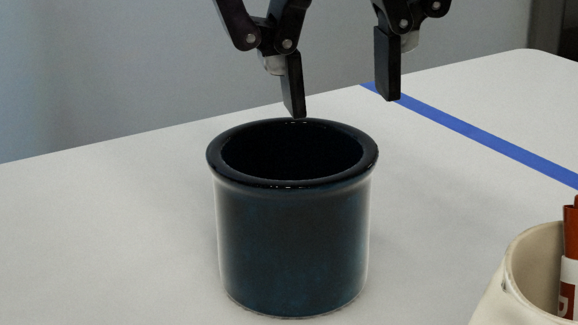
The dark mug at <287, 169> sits fifty-two centimetres from the camera.
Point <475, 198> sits sixty centimetres from the camera.
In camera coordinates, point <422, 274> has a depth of fifty-one centimetres.
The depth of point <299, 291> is forty-six centimetres.
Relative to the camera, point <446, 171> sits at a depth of sixty-five centimetres.
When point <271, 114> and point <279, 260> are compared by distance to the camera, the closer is point <279, 260>.
